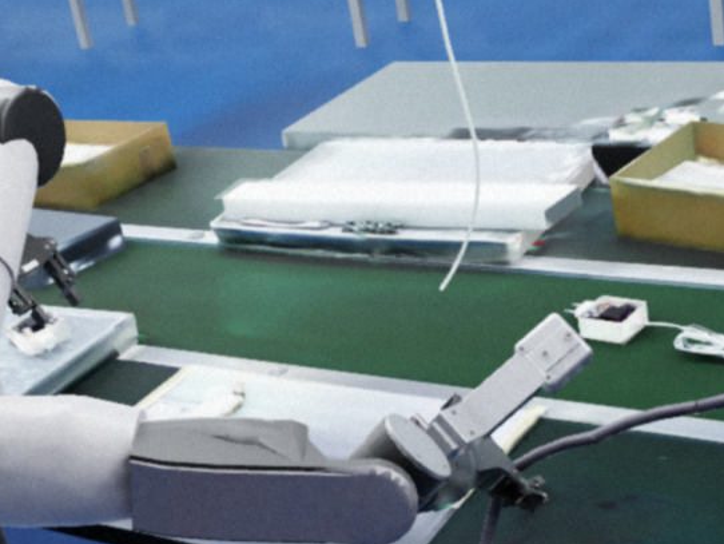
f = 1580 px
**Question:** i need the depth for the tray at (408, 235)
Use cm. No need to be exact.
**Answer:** around 207 centimeters

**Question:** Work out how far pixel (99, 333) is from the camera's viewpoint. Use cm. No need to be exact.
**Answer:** around 194 centimeters

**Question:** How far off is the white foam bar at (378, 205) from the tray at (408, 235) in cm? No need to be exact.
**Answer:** around 7 centimeters

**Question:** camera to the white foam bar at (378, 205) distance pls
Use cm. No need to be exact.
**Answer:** around 211 centimeters

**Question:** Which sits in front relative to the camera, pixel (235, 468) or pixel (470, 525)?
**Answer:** pixel (235, 468)

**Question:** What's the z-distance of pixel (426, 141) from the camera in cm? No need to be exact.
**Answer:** around 248 centimeters

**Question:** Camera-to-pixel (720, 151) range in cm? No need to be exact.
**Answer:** around 211 centimeters

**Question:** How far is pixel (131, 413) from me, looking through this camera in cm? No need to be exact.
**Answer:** around 107 centimeters

